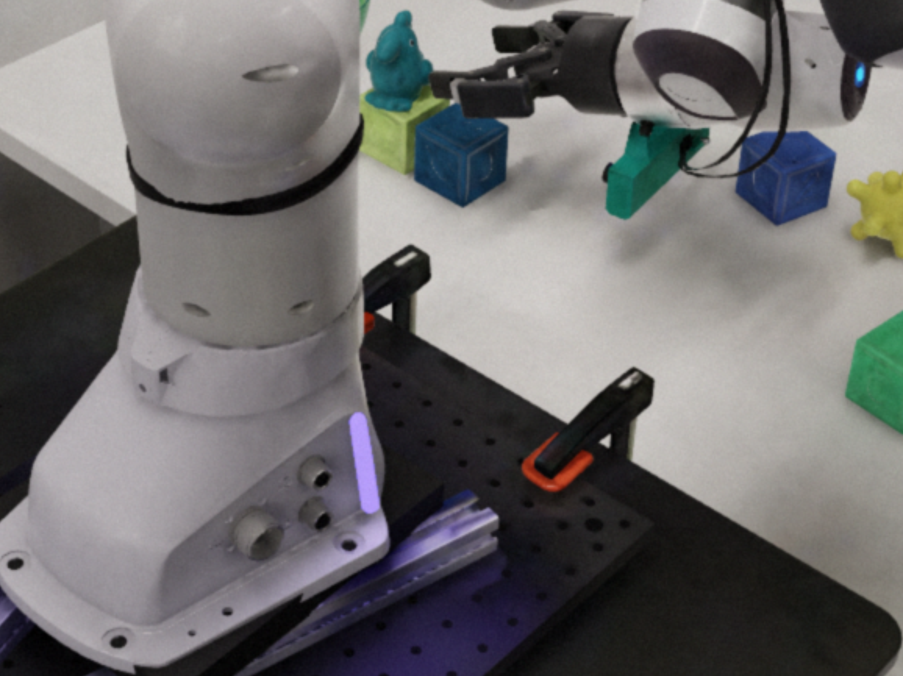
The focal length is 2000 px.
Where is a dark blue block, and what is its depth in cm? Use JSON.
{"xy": [449, 166], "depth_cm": 158.8}
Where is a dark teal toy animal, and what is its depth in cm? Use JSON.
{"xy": [408, 64], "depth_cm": 159.2}
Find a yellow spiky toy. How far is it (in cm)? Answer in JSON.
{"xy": [900, 202], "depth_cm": 154.3}
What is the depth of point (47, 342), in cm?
128.3
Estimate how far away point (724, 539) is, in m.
1.166
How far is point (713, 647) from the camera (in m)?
1.100
